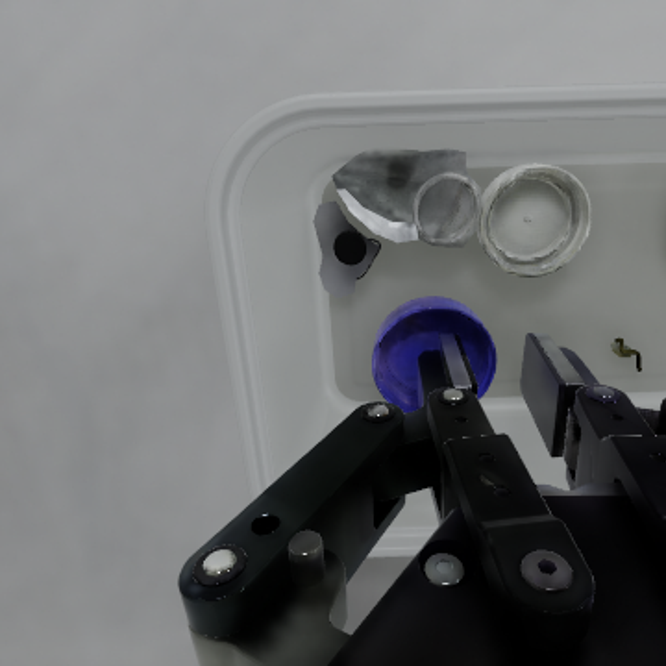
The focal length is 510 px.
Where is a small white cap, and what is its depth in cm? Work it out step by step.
Position in the image: (524, 243)
Edges: (525, 277), (543, 165)
Span in the image = √((543 - 525)² + (277 - 165)²) = 113 px
Real span ≈ 3.2 cm
Depth = focal length · real span / span in the image = 510 · 3.2 / 113 = 14.4 cm
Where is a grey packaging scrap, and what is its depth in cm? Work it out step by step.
Position in the image: (439, 197)
Edges: (344, 200), (480, 197)
Span in the image = √((480 - 344)² + (200 - 197)²) = 136 px
Real span ≈ 3.8 cm
Depth = focal length · real span / span in the image = 510 · 3.8 / 136 = 14.2 cm
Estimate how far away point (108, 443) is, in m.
0.187
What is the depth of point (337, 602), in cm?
8.0
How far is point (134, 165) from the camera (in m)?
0.150
